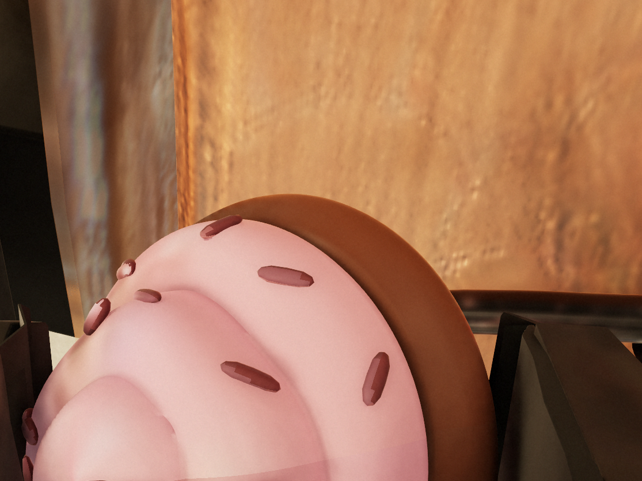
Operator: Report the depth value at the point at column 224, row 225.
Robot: About 2.9 in from the camera.
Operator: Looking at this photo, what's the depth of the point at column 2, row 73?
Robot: Around 20.1 in.
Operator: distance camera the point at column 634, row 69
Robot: It's 5.7 in away.
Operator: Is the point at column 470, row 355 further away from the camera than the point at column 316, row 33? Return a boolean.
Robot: False
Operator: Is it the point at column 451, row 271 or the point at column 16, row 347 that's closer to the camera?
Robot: The point at column 16, row 347 is closer.
